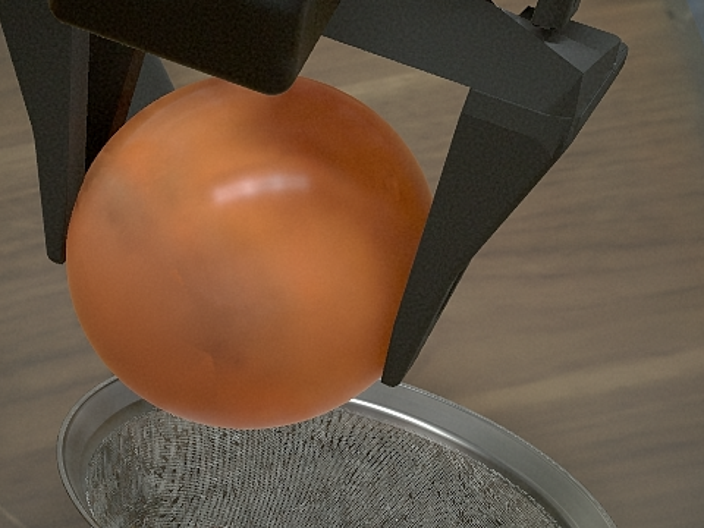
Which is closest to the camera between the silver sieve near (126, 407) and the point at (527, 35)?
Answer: the point at (527, 35)
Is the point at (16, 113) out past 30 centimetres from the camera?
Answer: yes
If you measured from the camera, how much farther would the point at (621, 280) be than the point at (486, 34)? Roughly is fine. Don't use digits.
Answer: twenty-five centimetres
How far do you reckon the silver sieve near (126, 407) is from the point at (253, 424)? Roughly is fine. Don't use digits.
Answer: twelve centimetres
